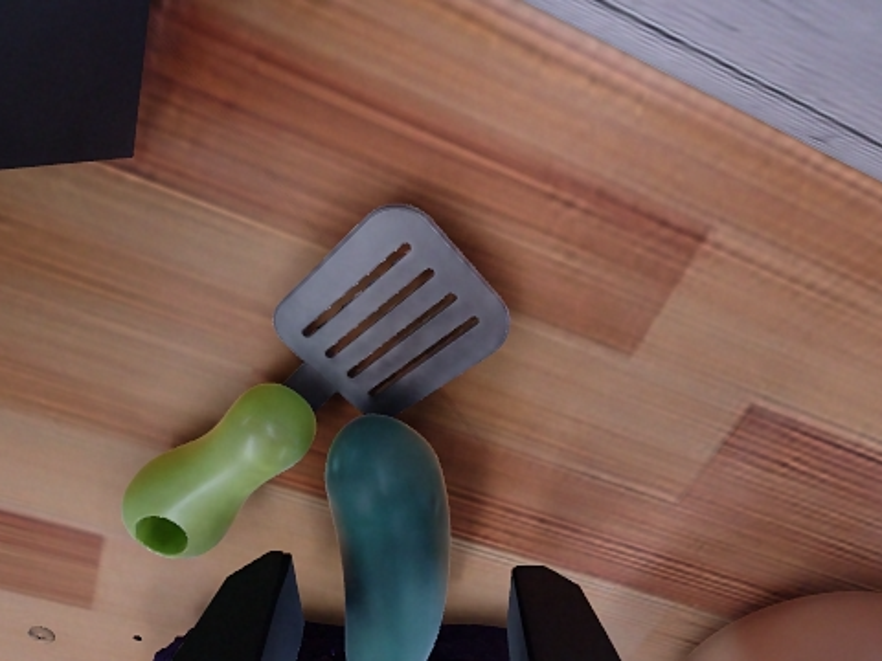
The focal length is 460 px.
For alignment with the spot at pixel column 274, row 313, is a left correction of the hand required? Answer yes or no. Yes
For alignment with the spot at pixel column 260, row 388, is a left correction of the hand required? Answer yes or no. Yes
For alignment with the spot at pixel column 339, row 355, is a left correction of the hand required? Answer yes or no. Yes
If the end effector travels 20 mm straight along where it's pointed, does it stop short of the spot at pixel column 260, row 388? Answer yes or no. No
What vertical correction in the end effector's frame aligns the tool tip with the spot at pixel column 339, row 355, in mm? The up/down move of the end effector in its own frame that lines it up with the spot at pixel column 339, row 355 is 50 mm up.
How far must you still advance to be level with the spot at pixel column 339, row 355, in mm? I'd say 13 mm.
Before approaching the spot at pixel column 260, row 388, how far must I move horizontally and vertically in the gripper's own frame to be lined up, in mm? The gripper should go 27 mm left and 45 mm up.
